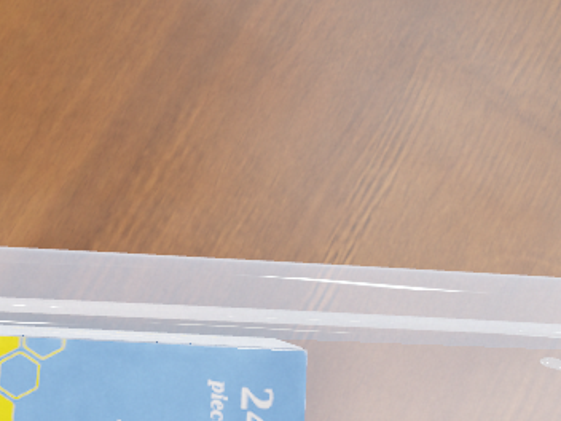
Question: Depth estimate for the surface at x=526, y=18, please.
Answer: 19.8 centimeters.

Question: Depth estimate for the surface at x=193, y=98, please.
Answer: 17.4 centimeters.

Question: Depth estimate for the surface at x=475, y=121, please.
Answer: 19.1 centimeters.

